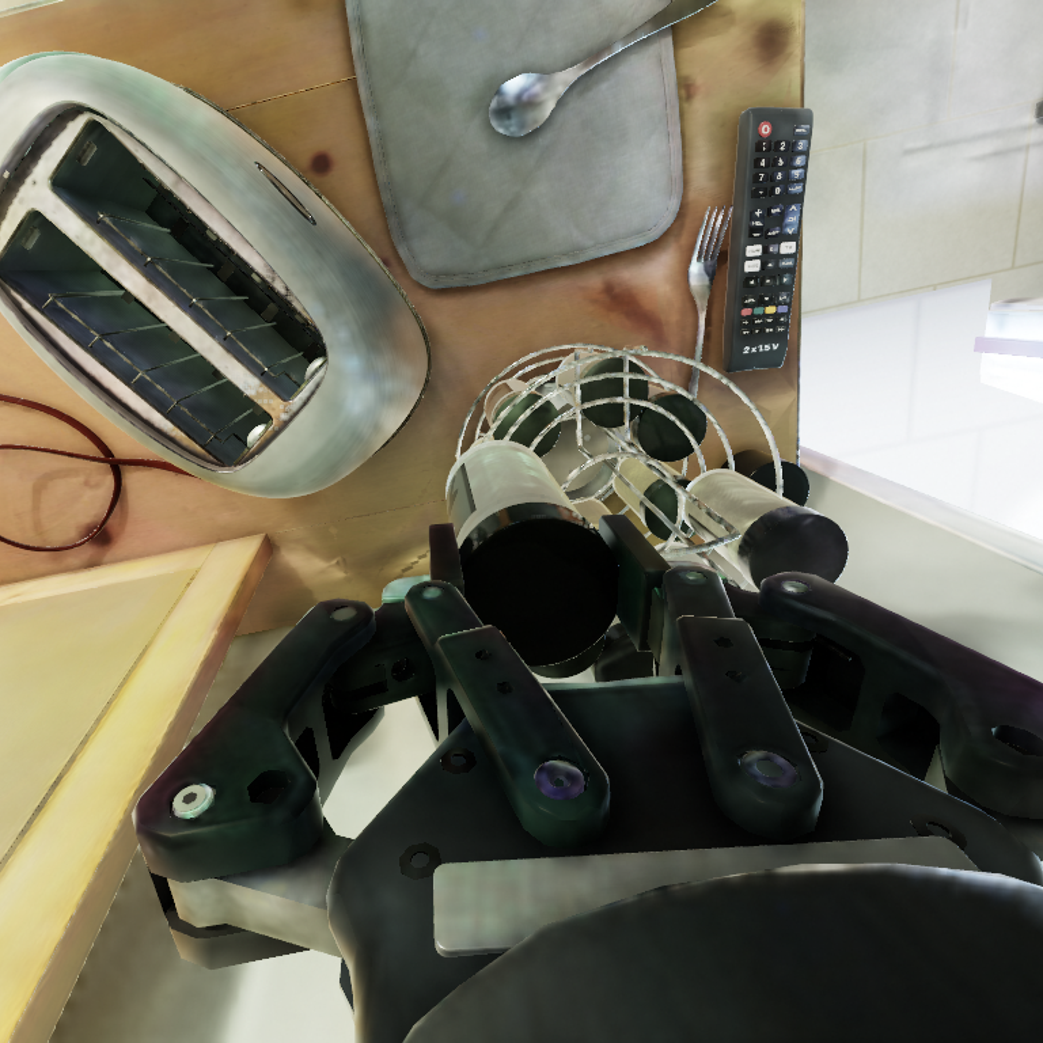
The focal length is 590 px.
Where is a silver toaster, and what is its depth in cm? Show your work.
Pixel: (99, 184)
Endpoints: (52, 370), (274, 148)
Apparent size = sqrt((274 - 52)^2 + (370 - 148)^2) = 314 px
Real size: about 17.5 cm
Distance = focal length * real size / apparent size = 590 * 17.5 / 314 = 32.9 cm
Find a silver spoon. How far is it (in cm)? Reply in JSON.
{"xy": [533, 91], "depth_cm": 39.9}
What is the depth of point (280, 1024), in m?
0.26
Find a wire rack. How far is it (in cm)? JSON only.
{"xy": [600, 456], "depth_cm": 32.2}
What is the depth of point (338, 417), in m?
0.31
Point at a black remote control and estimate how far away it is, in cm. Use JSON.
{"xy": [781, 193], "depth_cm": 41.1}
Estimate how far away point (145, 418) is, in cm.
31.0
